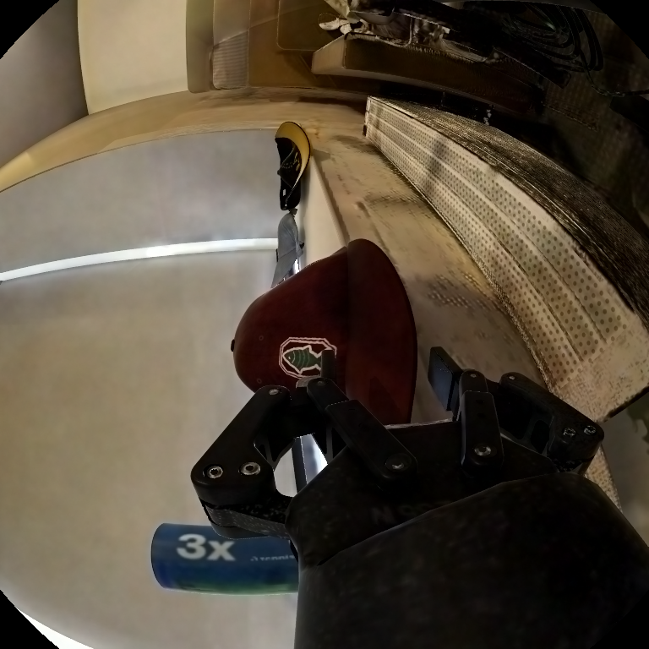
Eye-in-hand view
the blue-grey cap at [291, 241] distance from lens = 69.0 cm
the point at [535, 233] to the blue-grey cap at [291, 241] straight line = 56.4 cm
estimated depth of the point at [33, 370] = 55.2 cm
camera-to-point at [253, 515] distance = 6.4 cm
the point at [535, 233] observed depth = 22.1 cm
